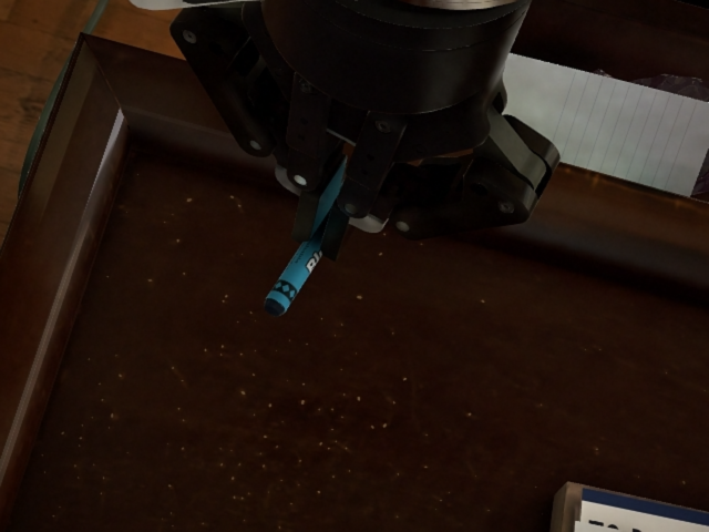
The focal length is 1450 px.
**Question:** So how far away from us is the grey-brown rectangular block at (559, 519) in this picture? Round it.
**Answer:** 55cm

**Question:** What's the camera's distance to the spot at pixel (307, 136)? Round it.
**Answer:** 46cm

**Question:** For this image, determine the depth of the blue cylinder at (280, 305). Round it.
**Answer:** 51cm

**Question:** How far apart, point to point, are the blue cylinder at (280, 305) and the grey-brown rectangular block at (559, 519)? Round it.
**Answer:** 14cm

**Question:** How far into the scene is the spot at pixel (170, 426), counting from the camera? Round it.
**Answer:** 55cm

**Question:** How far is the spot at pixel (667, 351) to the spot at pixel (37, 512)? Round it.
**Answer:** 26cm

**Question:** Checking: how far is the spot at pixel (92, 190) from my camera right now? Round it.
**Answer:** 57cm

